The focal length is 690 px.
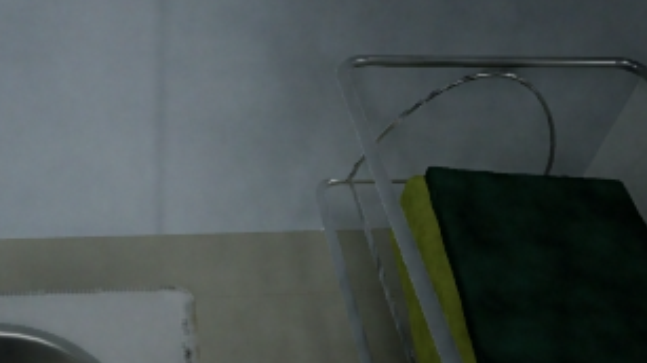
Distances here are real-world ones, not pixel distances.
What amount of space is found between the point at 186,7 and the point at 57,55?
0.038 metres

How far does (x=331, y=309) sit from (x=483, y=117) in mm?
79

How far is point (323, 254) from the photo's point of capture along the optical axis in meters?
0.243

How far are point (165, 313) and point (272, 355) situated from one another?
0.035 metres

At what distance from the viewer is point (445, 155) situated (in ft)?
0.779

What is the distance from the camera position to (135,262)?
0.739 ft

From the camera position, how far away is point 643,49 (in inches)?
8.78

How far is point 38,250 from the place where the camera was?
8.71 inches

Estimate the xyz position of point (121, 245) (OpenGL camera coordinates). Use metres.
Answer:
(-0.070, -0.022, -0.229)

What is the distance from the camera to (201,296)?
0.220 m

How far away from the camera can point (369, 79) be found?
20.8cm

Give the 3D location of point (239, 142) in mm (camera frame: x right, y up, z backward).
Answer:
(-27, 12, -215)

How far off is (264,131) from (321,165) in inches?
1.00

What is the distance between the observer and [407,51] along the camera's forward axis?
0.670 feet

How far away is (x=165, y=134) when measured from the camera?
0.676ft

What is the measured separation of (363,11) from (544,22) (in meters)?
0.054

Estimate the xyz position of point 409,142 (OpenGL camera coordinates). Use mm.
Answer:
(27, 13, -230)
